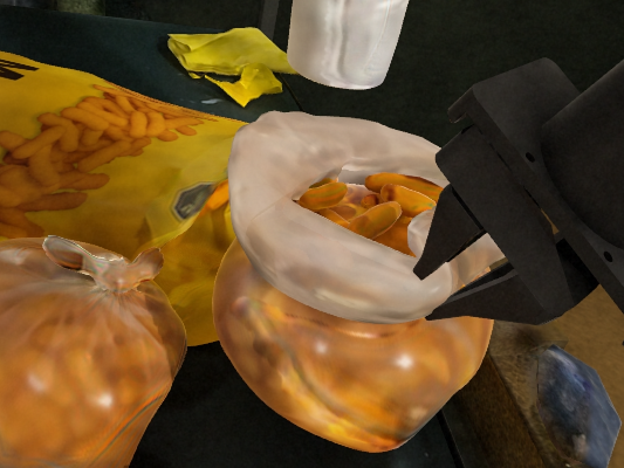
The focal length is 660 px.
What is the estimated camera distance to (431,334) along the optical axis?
0.31 m

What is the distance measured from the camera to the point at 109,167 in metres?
0.45

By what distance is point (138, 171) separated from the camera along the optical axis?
0.45 meters

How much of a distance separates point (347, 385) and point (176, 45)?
680 mm

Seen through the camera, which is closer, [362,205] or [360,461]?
[362,205]

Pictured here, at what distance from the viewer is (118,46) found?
893mm

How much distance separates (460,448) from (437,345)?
158.5 cm

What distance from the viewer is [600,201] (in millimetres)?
211

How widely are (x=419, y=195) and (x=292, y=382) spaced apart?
119 mm

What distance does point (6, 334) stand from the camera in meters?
0.33

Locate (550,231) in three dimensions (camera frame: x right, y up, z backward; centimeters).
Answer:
(7.9, 0.1, -22.1)

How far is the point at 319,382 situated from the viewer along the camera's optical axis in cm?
29.9

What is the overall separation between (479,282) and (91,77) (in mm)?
431

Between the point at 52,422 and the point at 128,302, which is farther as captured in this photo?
the point at 128,302

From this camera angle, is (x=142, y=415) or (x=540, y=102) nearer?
(x=540, y=102)

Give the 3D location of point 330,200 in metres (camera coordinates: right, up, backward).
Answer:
(0.010, 0.017, -0.346)

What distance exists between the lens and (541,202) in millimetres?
219
